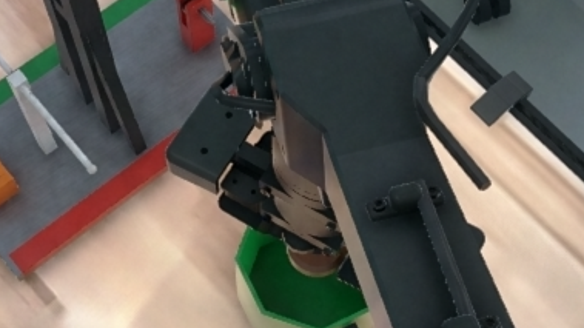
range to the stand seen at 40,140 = 0.816 m.
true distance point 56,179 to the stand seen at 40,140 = 0.034 m.
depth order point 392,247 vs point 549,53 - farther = Point 549,53.
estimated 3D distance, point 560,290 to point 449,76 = 0.195 m.
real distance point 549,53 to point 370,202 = 1.524 m.
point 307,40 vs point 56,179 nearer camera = Point 307,40.
